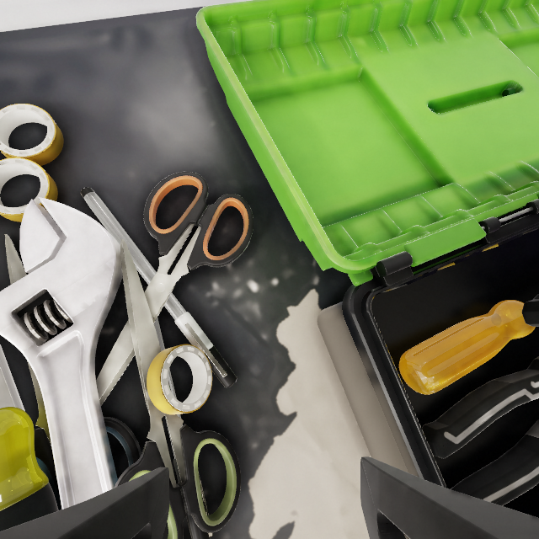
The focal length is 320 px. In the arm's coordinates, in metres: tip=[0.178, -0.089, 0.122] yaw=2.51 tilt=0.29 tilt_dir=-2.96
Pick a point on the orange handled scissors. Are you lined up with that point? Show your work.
Orange handled scissors: pixel (191, 255)
Going straight down, the gripper lands at: (233, 408)
Gap right in the image ~ -0.028 m
Gap up in the image ~ 0.090 m
Image right, in the arm's axes = (cos(yaw), sin(yaw)) = (cos(2.51), sin(2.51)) = (-0.807, 0.590)
Image up, in the arm's axes = (-sin(yaw), cos(yaw)) = (-0.590, -0.807)
Move = gap right * image right + gap up * image up = -0.028 * (-0.807, 0.590) + 0.090 * (-0.590, -0.807) = (-0.031, -0.089) m
Goal = tip + move = (0.178, -0.089) + (-0.031, -0.089) = (0.147, -0.178) m
Length of the move = sqrt((-0.031)**2 + (-0.089)**2) = 0.094 m
Lined up (within 0.02 m)? 0.094 >= 0.02, so no
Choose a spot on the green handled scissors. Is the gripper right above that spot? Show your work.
Green handled scissors: pixel (183, 500)
Going straight down, the gripper lands at: (233, 408)
Gap right in the image ~ -0.027 m
Gap up in the image ~ -0.039 m
Image right, in the arm's axes = (cos(yaw), sin(yaw)) = (cos(2.51), sin(2.51)) = (-0.807, 0.590)
Image up, in the arm's axes = (-sin(yaw), cos(yaw)) = (-0.590, -0.807)
Move = gap right * image right + gap up * image up = -0.027 * (-0.807, 0.590) + (-0.039) * (-0.590, -0.807) = (0.045, 0.016) m
Goal = tip + move = (0.178, -0.089) + (0.045, 0.016) = (0.223, -0.073) m
Length of the move = sqrt(0.045**2 + 0.016**2) = 0.048 m
Lined up (within 0.02 m)? 0.048 >= 0.02, so no
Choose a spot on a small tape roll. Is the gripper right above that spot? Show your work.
Small tape roll: pixel (49, 147)
Going straight down, the gripper lands at: (233, 408)
Gap right in the image ~ -0.114 m
Gap up in the image ~ 0.153 m
Image right, in the arm's axes = (cos(yaw), sin(yaw)) = (cos(2.51), sin(2.51)) = (-0.807, 0.590)
Image up, in the arm's axes = (-sin(yaw), cos(yaw)) = (-0.590, -0.807)
Move = gap right * image right + gap up * image up = -0.114 * (-0.807, 0.590) + 0.153 * (-0.590, -0.807) = (0.002, -0.191) m
Goal = tip + move = (0.178, -0.089) + (0.002, -0.191) = (0.180, -0.280) m
Length of the move = sqrt(0.002**2 + (-0.191)**2) = 0.191 m
Lined up (within 0.02 m)? 0.191 >= 0.02, so no
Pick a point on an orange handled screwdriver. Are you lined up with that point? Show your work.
Orange handled screwdriver: pixel (467, 342)
Going straight down, the gripper lands at: (233, 408)
Gap right in the image ~ 0.143 m
Gap up in the image ~ 0.039 m
Image right, in the arm's axes = (cos(yaw), sin(yaw)) = (cos(2.51), sin(2.51)) = (-0.807, 0.590)
Image up, in the arm's axes = (-sin(yaw), cos(yaw)) = (-0.590, -0.807)
Move = gap right * image right + gap up * image up = 0.143 * (-0.807, 0.590) + 0.039 * (-0.590, -0.807) = (-0.138, 0.053) m
Goal = tip + move = (0.178, -0.089) + (-0.138, 0.053) = (0.040, -0.036) m
Length of the move = sqrt((-0.138)**2 + 0.053**2) = 0.148 m
Lined up (within 0.02 m)? 0.148 >= 0.02, so no
